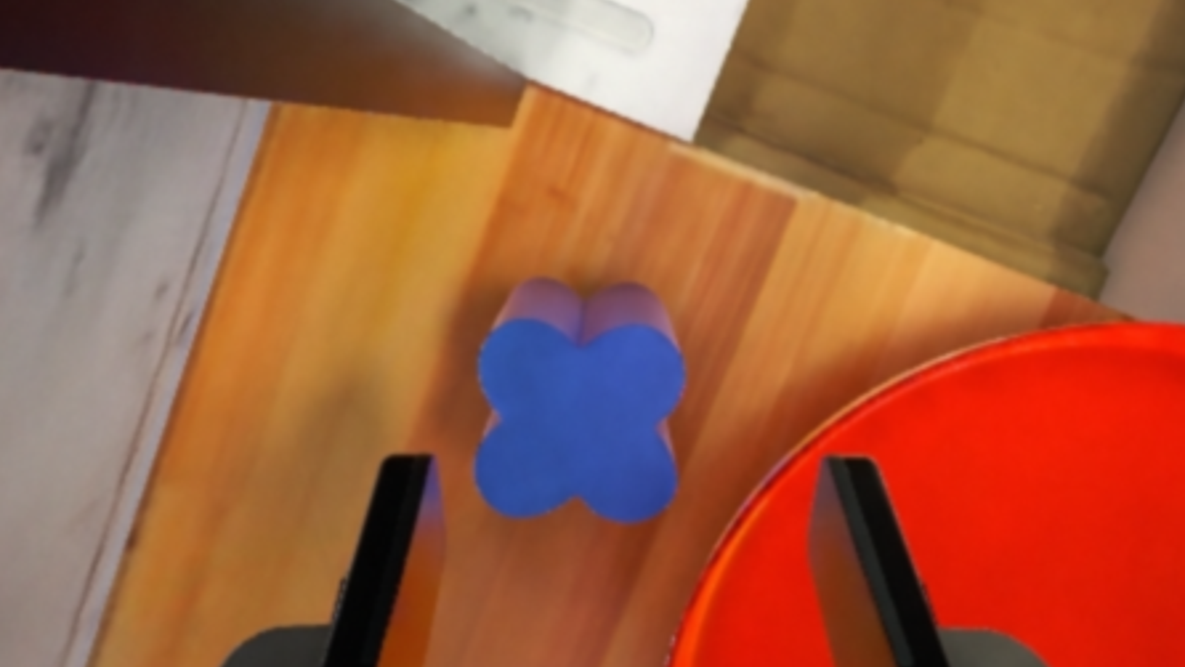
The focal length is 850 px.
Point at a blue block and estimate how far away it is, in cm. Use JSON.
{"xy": [604, 447], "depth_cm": 14.5}
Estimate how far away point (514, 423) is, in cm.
14.5
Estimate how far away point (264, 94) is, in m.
0.060
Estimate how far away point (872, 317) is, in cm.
18.3
